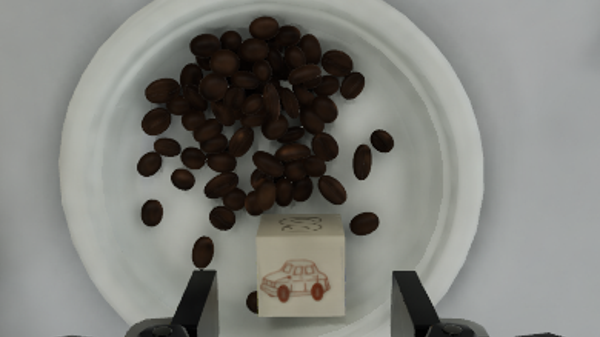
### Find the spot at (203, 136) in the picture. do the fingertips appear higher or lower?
lower

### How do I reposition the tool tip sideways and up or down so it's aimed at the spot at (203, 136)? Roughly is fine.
left: 4 centimeters, up: 4 centimeters

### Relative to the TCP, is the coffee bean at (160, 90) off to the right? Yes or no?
no

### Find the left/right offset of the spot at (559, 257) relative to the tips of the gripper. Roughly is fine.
right: 10 centimeters

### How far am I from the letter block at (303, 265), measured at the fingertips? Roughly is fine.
2 centimeters

